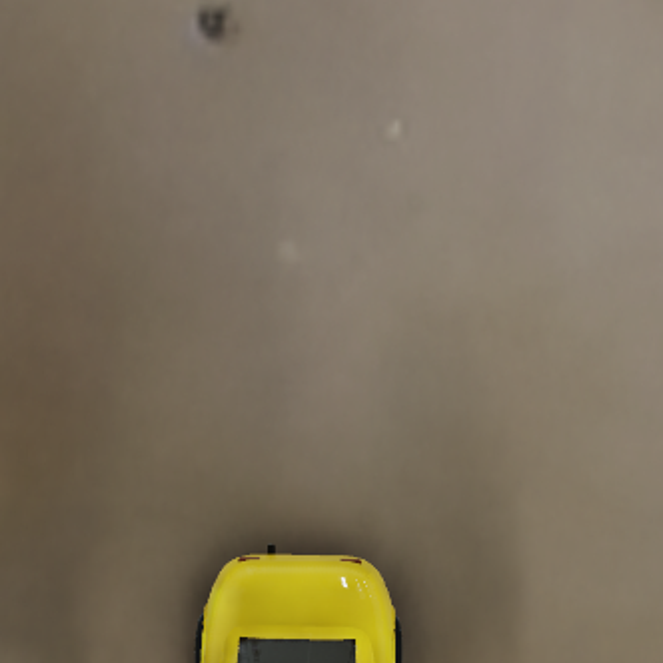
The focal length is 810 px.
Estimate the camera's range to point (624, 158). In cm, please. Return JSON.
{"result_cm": 20.7}

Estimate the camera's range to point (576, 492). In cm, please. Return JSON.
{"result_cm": 19.6}

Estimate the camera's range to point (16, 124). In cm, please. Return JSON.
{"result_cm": 20.6}

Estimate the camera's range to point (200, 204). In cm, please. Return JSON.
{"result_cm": 20.4}

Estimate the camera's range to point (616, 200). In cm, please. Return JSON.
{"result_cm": 20.6}

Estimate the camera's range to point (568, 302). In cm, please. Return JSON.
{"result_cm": 20.2}

